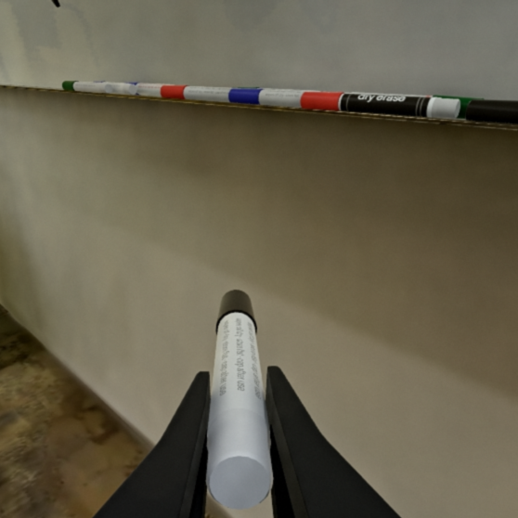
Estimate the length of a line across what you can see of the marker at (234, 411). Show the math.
Real size: about 1.5 cm
Edge pixels: (210, 411), (266, 411)
Apparent size = 266 - 210 = 56 px
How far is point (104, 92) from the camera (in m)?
0.651
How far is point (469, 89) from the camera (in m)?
0.369
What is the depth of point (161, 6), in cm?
60.3
